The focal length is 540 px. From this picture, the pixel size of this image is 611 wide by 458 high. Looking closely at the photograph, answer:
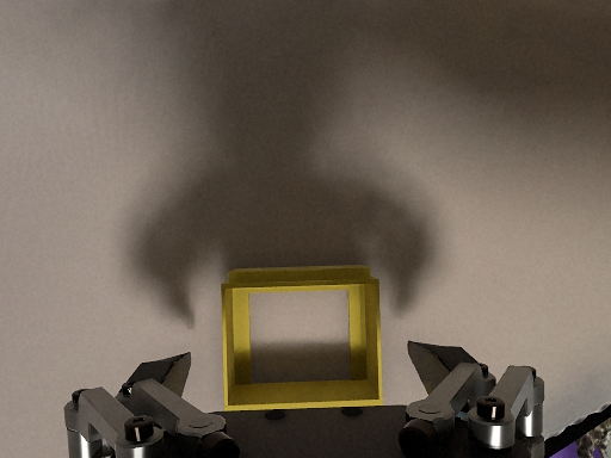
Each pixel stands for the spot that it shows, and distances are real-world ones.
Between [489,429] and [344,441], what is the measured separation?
3.2cm

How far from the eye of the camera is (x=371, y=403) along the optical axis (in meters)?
0.216

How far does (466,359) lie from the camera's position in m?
0.181

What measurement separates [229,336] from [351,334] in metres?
0.056

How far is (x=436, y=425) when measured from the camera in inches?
4.64

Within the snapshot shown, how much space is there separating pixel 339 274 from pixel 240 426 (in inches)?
3.83

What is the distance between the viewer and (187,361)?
217 millimetres

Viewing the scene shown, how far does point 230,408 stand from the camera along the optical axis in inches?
8.40

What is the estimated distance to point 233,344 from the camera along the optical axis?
242 mm

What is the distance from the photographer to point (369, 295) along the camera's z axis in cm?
23.3

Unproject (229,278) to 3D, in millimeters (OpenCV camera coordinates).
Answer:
(-31, 20, 218)

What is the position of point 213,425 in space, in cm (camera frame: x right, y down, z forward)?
(-2.0, 4.3, 11.9)

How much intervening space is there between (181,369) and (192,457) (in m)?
0.092

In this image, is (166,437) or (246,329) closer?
(166,437)

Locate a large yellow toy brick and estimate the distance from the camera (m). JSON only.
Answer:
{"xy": [365, 366], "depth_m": 0.246}

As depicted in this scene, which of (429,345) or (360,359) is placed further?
(360,359)

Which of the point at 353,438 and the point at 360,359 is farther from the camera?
the point at 360,359

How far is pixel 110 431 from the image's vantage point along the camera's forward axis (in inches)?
4.78
